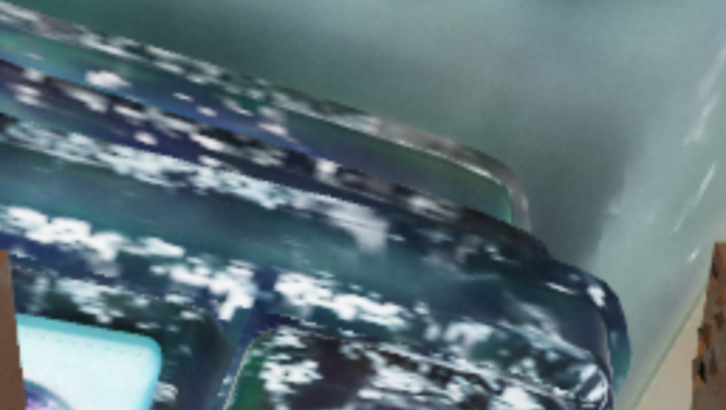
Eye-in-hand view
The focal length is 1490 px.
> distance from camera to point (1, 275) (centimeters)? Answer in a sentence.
Seen from the camera, point (1, 275) lies at a depth of 17.5 cm.
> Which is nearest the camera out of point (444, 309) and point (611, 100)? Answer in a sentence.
Depth-wise, of point (444, 309) and point (611, 100), the nearer is point (444, 309).
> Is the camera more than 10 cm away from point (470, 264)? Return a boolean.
true
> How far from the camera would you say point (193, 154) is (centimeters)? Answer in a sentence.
In this image, the depth of point (193, 154) is roughly 29.7 cm.
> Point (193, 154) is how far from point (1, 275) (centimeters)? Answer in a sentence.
The distance of point (1, 275) from point (193, 154) is about 12.4 cm.
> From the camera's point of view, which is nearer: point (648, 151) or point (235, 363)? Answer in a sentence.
Of point (648, 151) and point (235, 363), the one in front from the camera's view is point (235, 363).
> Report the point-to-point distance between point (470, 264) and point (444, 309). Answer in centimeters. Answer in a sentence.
Measured point to point, point (470, 264) and point (444, 309) are 1.5 cm apart.
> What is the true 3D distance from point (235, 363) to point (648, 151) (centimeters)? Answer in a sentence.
The distance of point (235, 363) from point (648, 151) is about 13.0 cm.
